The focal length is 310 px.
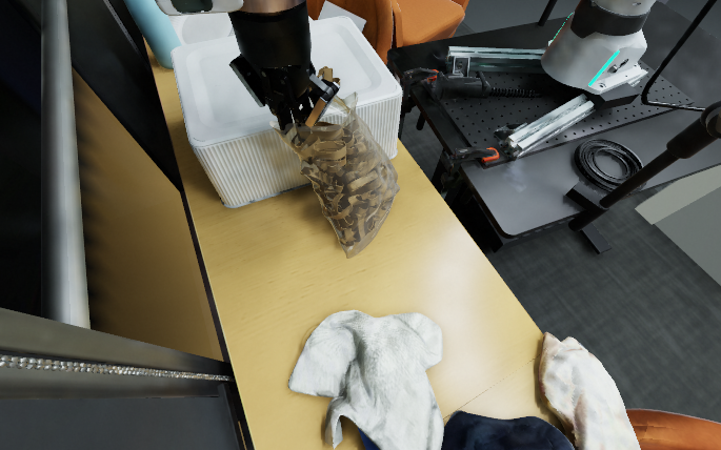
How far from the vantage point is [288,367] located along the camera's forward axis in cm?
46.5

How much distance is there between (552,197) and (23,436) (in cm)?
73.5

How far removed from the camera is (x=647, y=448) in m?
0.52

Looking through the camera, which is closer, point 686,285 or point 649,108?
point 649,108

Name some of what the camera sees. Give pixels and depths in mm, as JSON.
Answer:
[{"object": "cream cloth", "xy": [586, 394], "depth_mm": 419}, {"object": "white cloth", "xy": [408, 433], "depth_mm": 373}]

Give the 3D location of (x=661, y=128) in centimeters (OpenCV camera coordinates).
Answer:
(71.0, -22.8, 69.8)

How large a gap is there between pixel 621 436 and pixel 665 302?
1.30 meters

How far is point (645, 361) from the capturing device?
1.18 meters

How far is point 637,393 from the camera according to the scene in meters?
1.12

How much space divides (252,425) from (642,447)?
651 mm

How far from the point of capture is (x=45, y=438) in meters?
0.21

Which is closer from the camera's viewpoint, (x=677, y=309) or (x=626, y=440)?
(x=626, y=440)

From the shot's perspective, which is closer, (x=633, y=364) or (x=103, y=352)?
(x=103, y=352)

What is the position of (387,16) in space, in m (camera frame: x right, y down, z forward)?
(0.092, -0.689, 0.988)

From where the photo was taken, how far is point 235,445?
47.7cm

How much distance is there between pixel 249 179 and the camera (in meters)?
0.55

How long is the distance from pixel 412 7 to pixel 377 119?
1.29 metres

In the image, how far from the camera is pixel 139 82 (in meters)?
1.00
